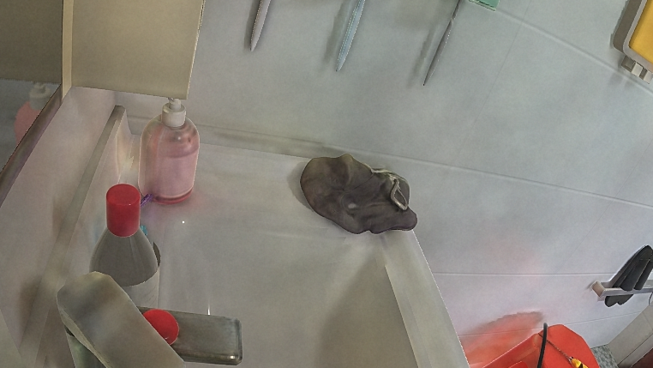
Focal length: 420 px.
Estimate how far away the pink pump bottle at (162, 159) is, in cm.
55.3
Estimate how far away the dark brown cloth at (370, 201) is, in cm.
65.2
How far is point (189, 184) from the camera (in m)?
0.561
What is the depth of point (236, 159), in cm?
66.0
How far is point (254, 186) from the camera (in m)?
0.638
